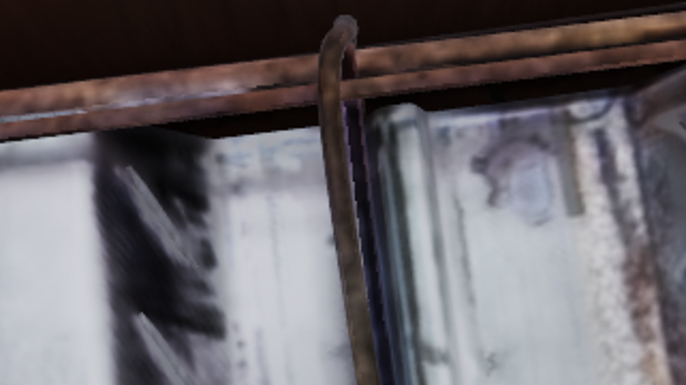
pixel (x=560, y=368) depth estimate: 45 cm
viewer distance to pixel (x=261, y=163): 47 cm
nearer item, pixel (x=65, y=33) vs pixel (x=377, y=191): pixel (x=377, y=191)
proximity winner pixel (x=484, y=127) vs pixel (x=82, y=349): pixel (x=82, y=349)
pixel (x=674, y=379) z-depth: 45 cm
